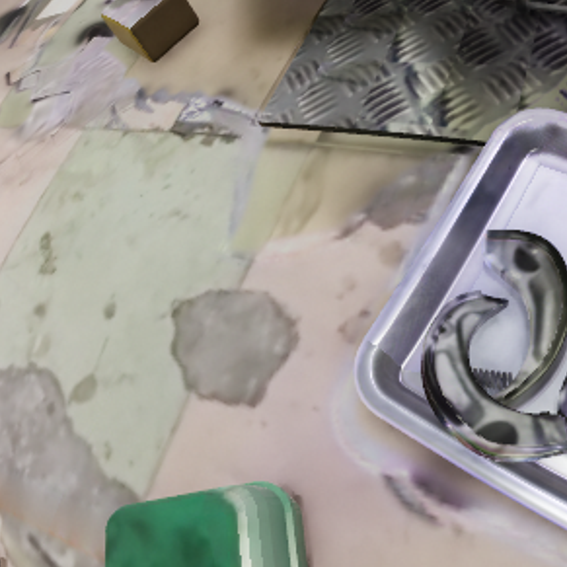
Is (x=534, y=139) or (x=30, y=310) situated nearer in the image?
(x=534, y=139)

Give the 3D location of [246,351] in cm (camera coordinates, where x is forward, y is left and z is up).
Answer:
(33.9, 2.4, -4.3)

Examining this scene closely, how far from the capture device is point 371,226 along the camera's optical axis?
0.338 m

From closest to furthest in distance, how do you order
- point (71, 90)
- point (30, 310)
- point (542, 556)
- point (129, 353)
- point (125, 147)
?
point (542, 556) < point (129, 353) < point (30, 310) < point (125, 147) < point (71, 90)

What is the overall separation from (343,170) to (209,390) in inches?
6.89

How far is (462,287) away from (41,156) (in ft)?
1.657

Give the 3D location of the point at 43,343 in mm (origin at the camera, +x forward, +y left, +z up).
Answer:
(431, 205, -56)

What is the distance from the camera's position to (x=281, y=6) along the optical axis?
505 millimetres

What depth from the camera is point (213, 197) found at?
41.5 cm

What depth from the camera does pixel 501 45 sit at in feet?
1.155

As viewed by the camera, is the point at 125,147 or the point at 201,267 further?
the point at 125,147

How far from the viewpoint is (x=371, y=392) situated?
0.270 metres

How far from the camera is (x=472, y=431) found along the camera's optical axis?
216 mm

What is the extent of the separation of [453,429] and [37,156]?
55.6 centimetres

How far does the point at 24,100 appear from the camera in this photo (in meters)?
0.693

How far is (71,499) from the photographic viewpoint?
0.349m

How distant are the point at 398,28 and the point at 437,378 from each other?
308 millimetres
